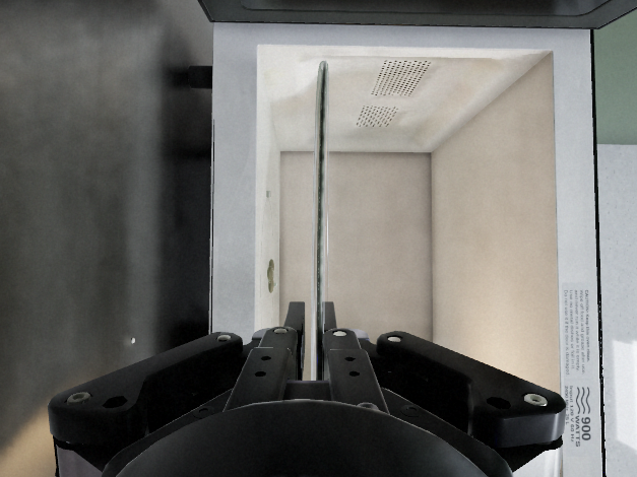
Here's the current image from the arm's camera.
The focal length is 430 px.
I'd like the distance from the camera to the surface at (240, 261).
I'd estimate 0.279 metres.
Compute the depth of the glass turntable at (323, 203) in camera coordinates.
I'd say 0.161 metres.
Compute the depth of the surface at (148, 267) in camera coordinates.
Roughly 0.230 metres.
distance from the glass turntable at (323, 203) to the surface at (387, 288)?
Estimated: 0.415 metres.
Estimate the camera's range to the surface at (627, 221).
It's roughly 0.857 metres from the lens.
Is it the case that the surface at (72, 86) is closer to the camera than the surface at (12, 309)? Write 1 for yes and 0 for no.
0
